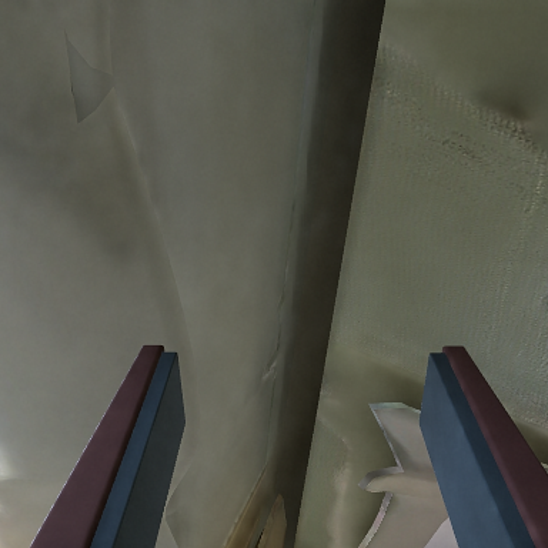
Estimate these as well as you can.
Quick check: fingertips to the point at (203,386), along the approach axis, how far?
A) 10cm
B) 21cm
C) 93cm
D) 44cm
A)
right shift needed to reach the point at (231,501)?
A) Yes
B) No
B)
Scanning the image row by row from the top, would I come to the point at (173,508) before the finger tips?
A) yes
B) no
B)
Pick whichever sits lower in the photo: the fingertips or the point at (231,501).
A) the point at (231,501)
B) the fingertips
A)
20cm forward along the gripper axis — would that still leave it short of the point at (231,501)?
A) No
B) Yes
A)
